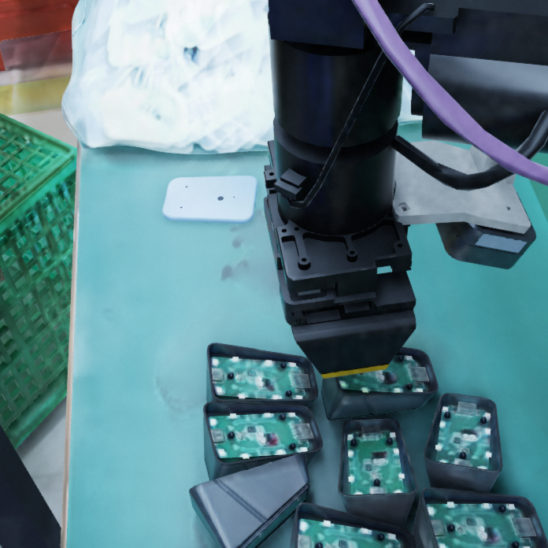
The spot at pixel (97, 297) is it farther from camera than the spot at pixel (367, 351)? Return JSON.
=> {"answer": true}
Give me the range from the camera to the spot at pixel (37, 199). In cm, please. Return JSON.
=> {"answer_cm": 122.7}
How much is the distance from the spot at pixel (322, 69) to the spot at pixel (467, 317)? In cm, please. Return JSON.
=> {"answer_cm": 29.6}
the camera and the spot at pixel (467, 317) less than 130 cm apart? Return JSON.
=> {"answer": true}
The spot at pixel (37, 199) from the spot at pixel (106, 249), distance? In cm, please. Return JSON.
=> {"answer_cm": 59.6}
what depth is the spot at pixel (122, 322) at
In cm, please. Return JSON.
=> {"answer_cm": 62.5}
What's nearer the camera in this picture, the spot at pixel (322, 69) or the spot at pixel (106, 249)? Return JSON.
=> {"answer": "spot at pixel (322, 69)"}
